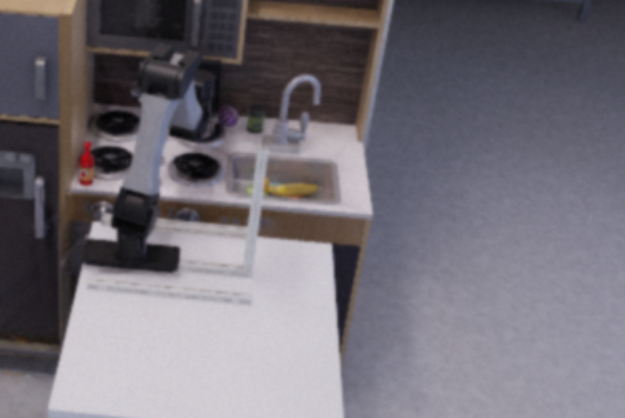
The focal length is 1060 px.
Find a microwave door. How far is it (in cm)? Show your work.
Position in the image: (143, 5)
Endpoints: (86, 11), (204, 20)
Size in the image = √((204 - 86)² + (20 - 11)²) = 118 px
True size ≈ 26.9 cm
Depth = focal length × true size / size in the image = 1060 × 26.9 / 118 = 241.6 cm
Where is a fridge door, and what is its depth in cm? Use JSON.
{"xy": [10, 210], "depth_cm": 247.7}
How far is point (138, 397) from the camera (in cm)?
189.7
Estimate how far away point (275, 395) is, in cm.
191.7
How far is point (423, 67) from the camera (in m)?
4.28
